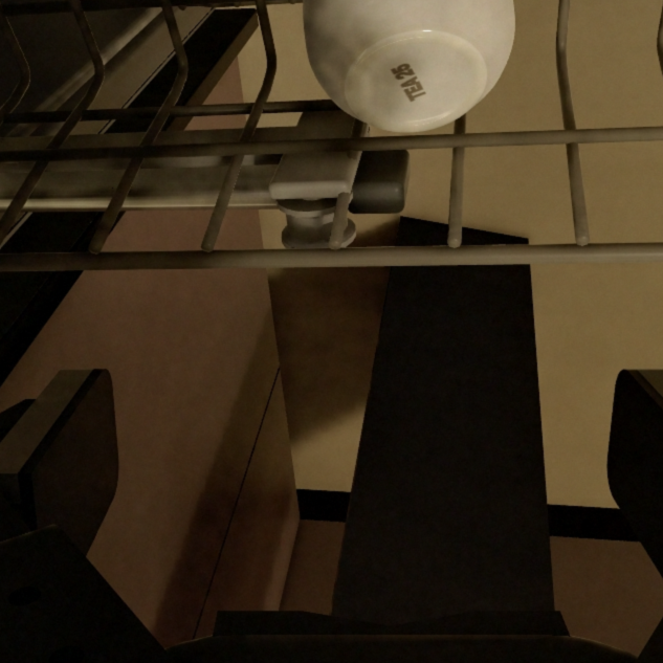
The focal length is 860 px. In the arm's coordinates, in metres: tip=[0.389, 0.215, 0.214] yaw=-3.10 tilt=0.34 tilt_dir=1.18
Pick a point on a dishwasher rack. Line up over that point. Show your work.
Dishwasher rack: at (321, 233)
Spot straight below the gripper: (421, 87)
Error right in the picture ≈ -0.028 m
Error up in the picture ≈ -0.043 m
Picture right, in the arm's axes = (cos(yaw), sin(yaw)) = (cos(-3.10), sin(-3.10)) = (-0.999, -0.042)
Picture up, in the arm's axes = (-sin(yaw), cos(yaw)) = (0.042, -0.999)
Move = error right × picture right + error up × picture up = -0.028 × (-0.999, -0.042) + (-0.043) × (0.042, -0.999) = (0.026, 0.044) m
Goal = tip + move = (0.389, 0.215) + (0.026, 0.044) = (0.415, 0.259) m
Distance to move = √(0.026² + 0.044²) = 0.051 m
Lined up before the move (within 0.02 m)? 0.051 ≥ 0.02, so no
